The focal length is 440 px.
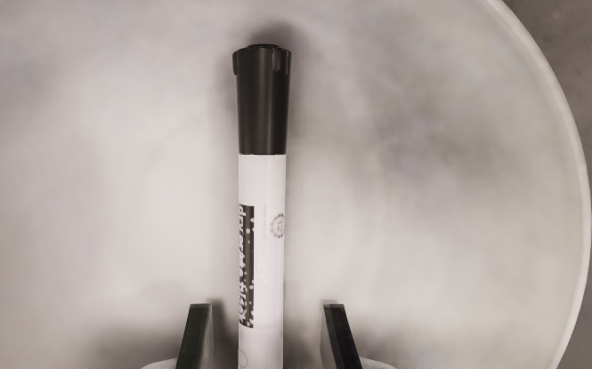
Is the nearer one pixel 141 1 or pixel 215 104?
pixel 141 1

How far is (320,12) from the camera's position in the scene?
0.14m

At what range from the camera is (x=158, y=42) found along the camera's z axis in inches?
5.49

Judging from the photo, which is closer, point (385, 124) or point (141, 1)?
point (141, 1)

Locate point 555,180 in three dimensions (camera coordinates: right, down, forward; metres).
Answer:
(0.064, 0.000, 0.116)

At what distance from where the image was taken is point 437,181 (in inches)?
6.10

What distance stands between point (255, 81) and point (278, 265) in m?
0.06

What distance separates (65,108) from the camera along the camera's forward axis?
0.14 meters

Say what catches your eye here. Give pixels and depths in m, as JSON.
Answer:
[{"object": "marker", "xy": [255, 186], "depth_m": 0.139}]

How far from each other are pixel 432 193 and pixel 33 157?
133mm

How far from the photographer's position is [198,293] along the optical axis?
0.554 feet

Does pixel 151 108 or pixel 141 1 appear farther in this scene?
pixel 151 108

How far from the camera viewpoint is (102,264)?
6.24 inches

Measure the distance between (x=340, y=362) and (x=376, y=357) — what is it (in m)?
0.05

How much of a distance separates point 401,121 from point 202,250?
0.09m

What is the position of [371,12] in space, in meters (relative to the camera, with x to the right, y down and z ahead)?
(0.020, -0.047, 0.128)

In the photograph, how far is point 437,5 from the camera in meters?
0.11

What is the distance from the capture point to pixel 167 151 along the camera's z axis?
0.523ft
